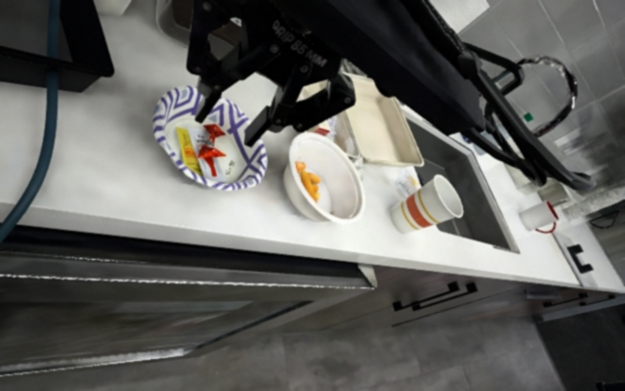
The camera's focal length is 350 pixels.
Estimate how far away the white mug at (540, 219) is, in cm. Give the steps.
Actual span ≈ 13.5 cm
Edges: (525, 227), (555, 212)
Span in the image = √((555 − 525)² + (227 − 212)²) = 34 px
Depth = focal length × actual span ÷ span in the image = 350 × 13.5 ÷ 34 = 139.0 cm
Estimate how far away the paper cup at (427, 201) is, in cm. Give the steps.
Actual span ≈ 13.5 cm
Edges: (389, 214), (456, 193)
Span in the image = √((456 − 389)² + (214 − 193)²) = 70 px
Depth = focal length × actual span ÷ span in the image = 350 × 13.5 ÷ 70 = 67.5 cm
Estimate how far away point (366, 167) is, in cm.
73.5
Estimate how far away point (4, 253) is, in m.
0.315
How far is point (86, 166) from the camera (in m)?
0.345
